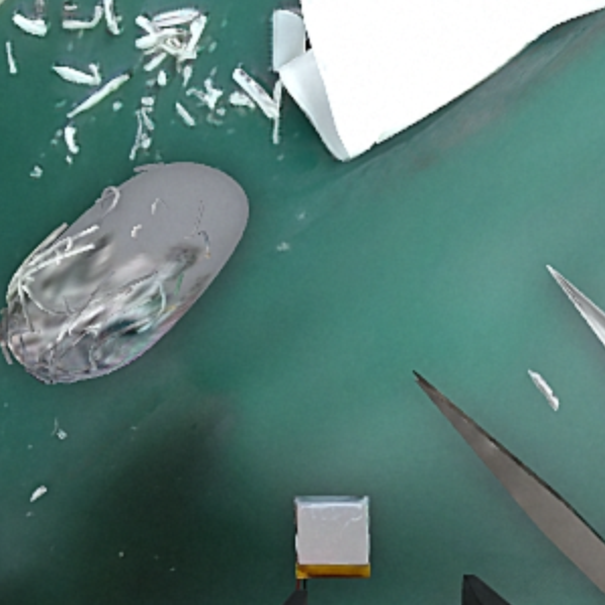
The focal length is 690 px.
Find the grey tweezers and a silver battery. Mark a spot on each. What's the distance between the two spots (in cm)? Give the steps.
Grey tweezers: at (533, 500), depth ≈ 16.9 cm
Silver battery: at (336, 531), depth ≈ 17.3 cm
Difference across the image ≈ 4.9 cm
Depth difference = 17.3 - 16.9 = 0.4 cm
Straight-line distance = √(difference across the image² + depth difference²) = √(4.9² + 0.4²) = 4.9 cm
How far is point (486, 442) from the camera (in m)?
0.166
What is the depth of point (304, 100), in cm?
14.9
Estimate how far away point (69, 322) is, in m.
0.150
